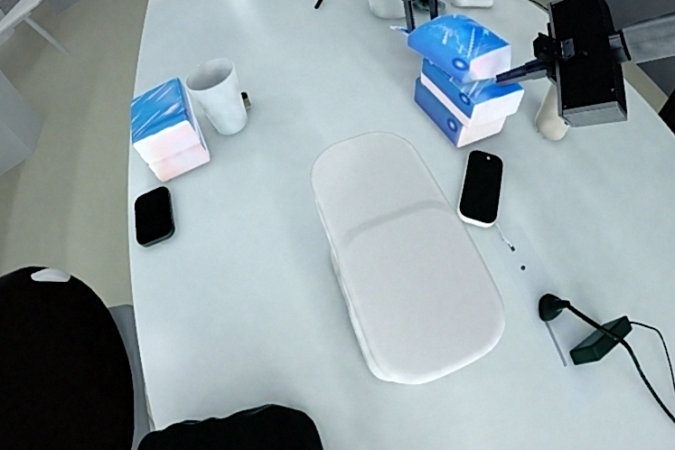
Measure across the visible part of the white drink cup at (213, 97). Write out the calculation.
Physical size ~ 7.4 cm
Opposite edges: (197, 102), (240, 91)
Apparent size = sqrt((240 - 197)**2 + (102 - 91)**2) = 44 px
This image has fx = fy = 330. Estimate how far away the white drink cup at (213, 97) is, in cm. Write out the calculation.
Depth = focal length * physical size / apparent size = 330 * 7.4 / 44 = 55.5 cm
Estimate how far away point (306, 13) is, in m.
0.802
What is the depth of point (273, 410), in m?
0.280
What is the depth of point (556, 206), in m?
0.421
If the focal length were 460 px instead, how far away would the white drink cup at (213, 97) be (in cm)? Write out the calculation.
Depth = focal length * physical size / apparent size = 460 * 7.4 / 44 = 77.4 cm
